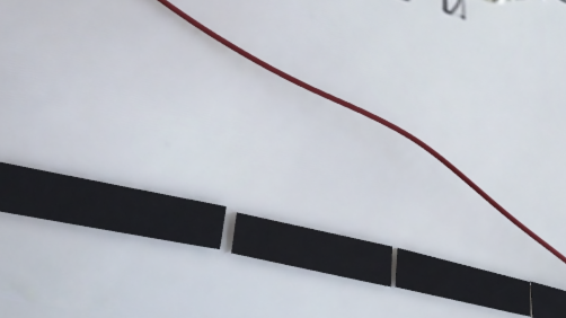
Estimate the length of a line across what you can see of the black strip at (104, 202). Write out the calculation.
Real size: about 1.9 cm
Endpoints: (100, 228), (108, 183)
Size in the image = sqrt((108 - 100)^2 + (228 - 183)^2) = 46 px
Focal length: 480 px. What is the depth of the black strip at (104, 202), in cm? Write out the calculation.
Depth = focal length * real size / size in the image = 480 * 1.9 / 46 = 19.8 cm
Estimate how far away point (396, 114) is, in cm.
24.5
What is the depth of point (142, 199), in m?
0.20
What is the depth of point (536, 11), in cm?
28.5
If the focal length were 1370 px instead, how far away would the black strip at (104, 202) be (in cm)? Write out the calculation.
Depth = focal length * real size / size in the image = 1370 * 1.9 / 46 = 56.6 cm
